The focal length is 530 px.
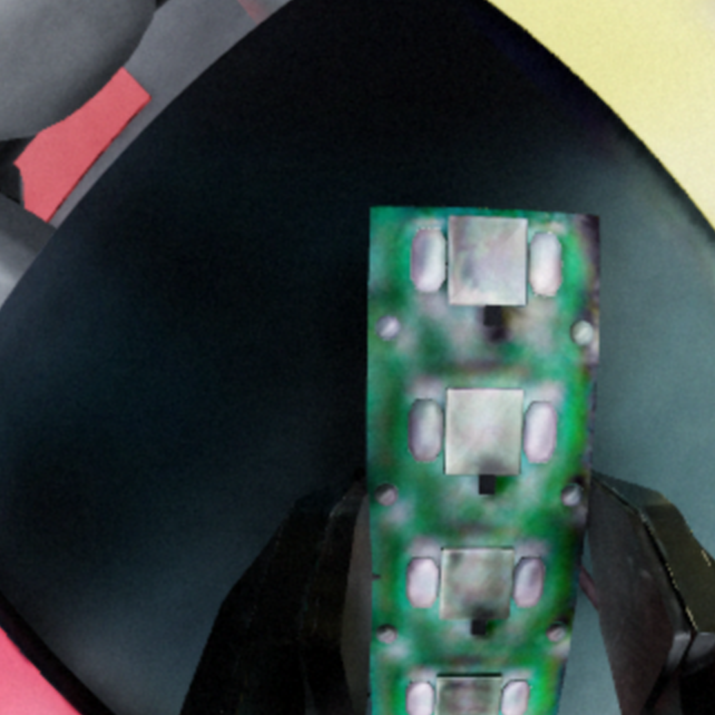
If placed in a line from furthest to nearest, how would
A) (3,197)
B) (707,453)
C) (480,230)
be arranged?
1. (3,197)
2. (707,453)
3. (480,230)

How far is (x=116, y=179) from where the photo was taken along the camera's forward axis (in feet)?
0.409

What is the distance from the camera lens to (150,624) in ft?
0.429

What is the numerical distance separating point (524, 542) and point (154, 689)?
0.124m

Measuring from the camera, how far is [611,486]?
0.083 m

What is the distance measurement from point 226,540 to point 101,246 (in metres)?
0.082

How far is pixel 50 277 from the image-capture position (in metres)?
0.129

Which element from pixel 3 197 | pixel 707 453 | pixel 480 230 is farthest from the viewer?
pixel 3 197

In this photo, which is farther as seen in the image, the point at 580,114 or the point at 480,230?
the point at 580,114

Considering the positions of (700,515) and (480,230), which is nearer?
(480,230)

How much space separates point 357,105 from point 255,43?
3.4 cm

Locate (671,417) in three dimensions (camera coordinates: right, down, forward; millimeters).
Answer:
(74, 14, 109)

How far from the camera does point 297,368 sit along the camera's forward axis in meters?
0.120

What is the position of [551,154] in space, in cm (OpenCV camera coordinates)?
(4.3, -4.7, 11.0)

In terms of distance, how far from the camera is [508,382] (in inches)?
3.50

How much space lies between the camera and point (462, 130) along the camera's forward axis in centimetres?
11.2

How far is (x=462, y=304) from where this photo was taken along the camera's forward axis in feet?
0.288

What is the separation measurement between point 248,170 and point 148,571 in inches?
4.21

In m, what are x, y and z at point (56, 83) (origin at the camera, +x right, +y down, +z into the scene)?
(-0.120, -0.106, 0.166)

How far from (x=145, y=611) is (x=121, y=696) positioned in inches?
1.59

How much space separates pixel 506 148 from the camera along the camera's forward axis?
11.1 cm
